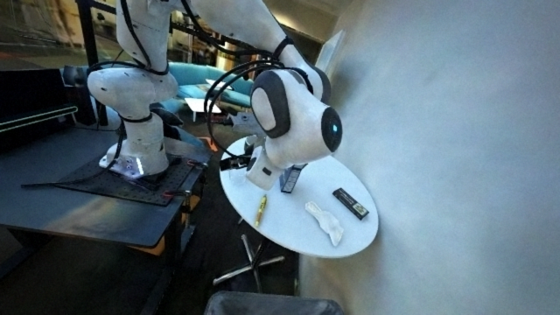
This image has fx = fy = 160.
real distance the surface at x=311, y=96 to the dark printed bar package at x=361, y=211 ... 24.1 inches
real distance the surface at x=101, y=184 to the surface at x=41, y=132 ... 15.6 inches
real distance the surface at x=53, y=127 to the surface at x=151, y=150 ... 20.4 inches
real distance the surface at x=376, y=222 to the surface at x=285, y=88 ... 27.9 inches
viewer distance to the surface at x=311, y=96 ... 10.4 inches
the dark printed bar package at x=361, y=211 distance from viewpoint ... 27.2 inches
